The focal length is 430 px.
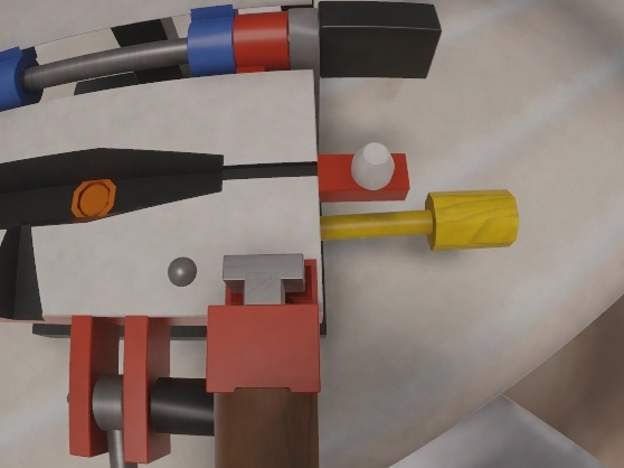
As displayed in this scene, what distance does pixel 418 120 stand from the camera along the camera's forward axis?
0.224m

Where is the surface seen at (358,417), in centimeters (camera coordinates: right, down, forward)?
(2.1, 8.0, 17.8)

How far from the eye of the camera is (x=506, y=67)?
0.240 metres

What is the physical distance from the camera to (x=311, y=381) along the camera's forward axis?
0.232 ft

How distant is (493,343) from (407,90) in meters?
0.143

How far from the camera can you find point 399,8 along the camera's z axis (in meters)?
0.106

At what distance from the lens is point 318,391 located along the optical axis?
7.0 centimetres

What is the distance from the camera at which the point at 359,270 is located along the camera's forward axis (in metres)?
0.198

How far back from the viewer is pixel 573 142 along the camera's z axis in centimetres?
22.4

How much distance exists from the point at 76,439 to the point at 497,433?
358 mm

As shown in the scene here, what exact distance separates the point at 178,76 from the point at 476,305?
16.9 centimetres

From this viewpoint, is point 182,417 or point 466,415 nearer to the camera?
point 182,417

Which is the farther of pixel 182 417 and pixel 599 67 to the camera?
pixel 599 67

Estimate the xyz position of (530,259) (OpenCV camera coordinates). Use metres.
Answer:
(0.111, 0.012, 0.202)

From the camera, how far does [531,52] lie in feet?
0.807

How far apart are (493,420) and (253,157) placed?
0.346 metres

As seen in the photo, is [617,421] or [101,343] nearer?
[101,343]
